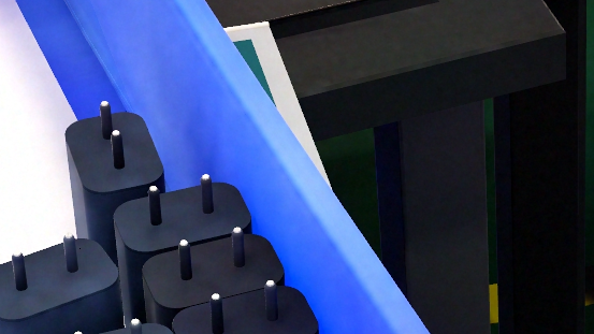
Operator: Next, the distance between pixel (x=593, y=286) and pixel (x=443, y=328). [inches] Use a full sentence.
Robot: Taking depth into account, pixel (x=593, y=286) and pixel (x=443, y=328) are 33 in apart.
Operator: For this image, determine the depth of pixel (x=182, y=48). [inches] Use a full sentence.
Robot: Along the camera's viewing axis, pixel (x=182, y=48) is 27 in out.
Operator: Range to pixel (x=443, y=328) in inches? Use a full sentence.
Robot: Measured from the camera, pixel (x=443, y=328) is 43 in away.
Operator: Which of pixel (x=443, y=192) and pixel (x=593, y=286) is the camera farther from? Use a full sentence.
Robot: Of pixel (x=443, y=192) and pixel (x=593, y=286), the one sitting further away is pixel (x=593, y=286).
